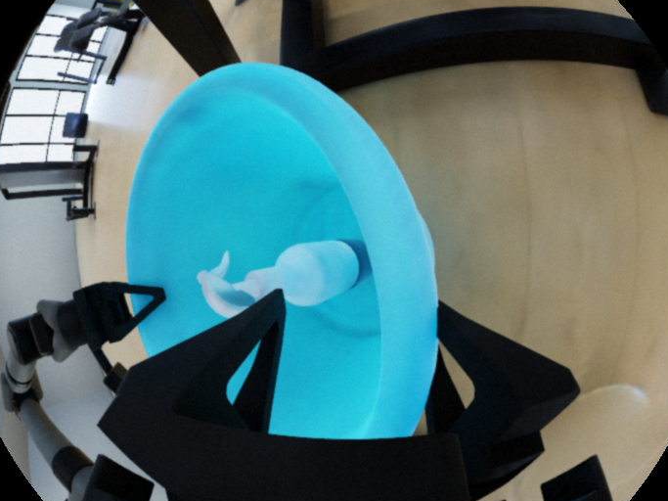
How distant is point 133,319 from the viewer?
22.5cm

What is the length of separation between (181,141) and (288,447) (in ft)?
0.788

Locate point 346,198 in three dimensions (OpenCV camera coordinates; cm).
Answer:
(1.9, -7.9, 38.9)

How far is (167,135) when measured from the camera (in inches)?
6.98

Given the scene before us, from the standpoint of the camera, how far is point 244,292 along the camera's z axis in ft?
0.657

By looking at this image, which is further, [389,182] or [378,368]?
[378,368]

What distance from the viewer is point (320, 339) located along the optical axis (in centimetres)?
38.0

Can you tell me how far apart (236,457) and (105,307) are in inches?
11.32

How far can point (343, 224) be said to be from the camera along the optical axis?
1.296 ft

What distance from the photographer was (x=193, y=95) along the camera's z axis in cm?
13.8

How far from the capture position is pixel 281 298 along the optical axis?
4.32 inches

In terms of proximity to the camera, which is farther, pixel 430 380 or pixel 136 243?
pixel 136 243

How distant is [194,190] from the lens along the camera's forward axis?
0.847 feet

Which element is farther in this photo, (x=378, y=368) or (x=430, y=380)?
(x=378, y=368)

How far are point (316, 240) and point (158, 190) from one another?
25.4cm

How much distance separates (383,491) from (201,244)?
0.334m

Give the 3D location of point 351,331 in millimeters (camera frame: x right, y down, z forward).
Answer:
(28, 128, 402)

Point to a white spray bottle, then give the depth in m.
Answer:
(347, 261), 0.301 m
